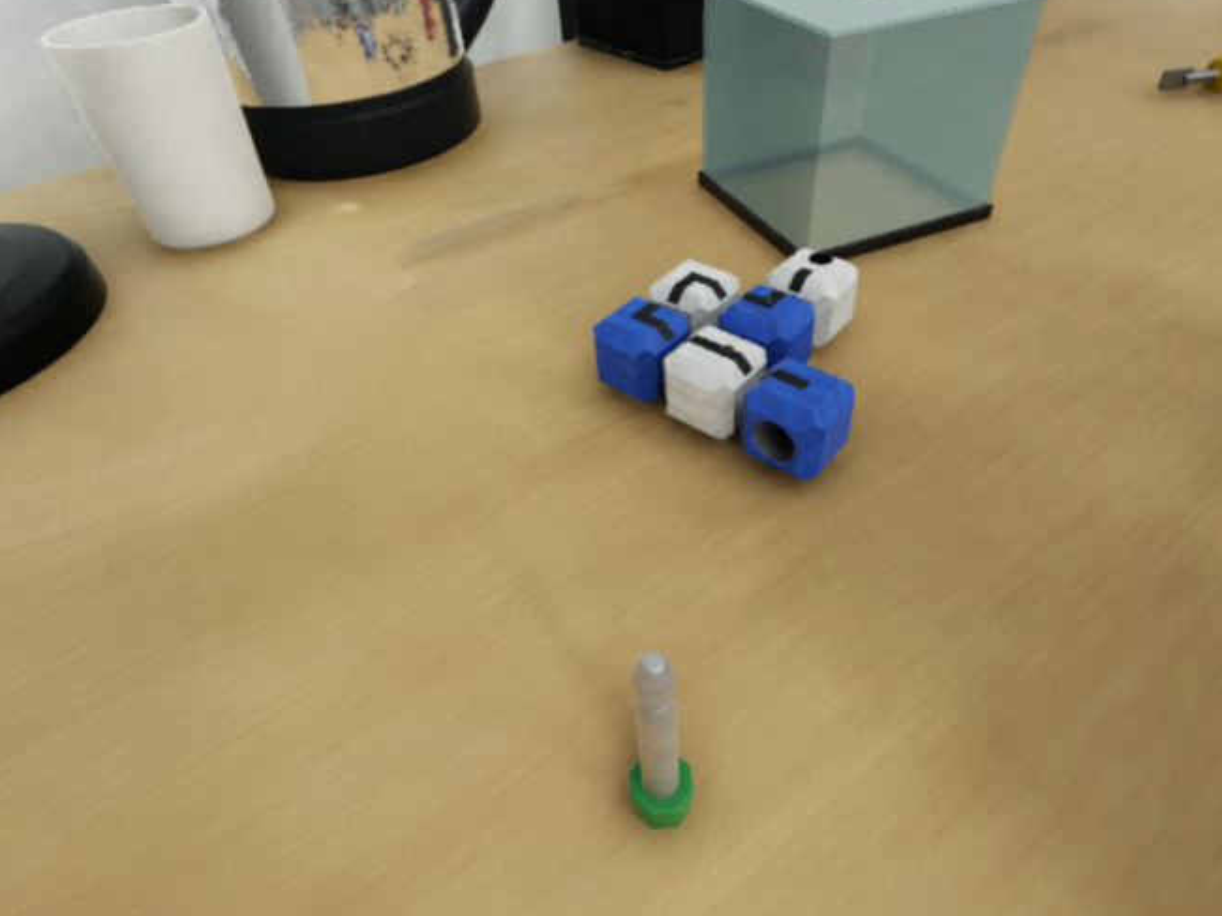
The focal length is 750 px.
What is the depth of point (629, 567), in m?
0.221
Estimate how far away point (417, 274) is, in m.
0.354
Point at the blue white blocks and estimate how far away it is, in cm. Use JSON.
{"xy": [748, 357], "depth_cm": 24.7}
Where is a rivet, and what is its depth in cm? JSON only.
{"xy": [661, 763], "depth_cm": 15.1}
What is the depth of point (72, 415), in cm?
29.0
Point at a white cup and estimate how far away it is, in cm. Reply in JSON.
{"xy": [175, 134], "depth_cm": 34.6}
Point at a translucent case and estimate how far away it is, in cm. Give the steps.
Position in the image: (860, 115)
Edges: (704, 73), (1022, 82)
Size in the image = √((1022 - 704)² + (82 - 73)²) = 318 px
Real size ≈ 13.8 cm
Distance from the camera = focal length · real size / size in the image = 750 · 13.8 / 318 = 32.5 cm
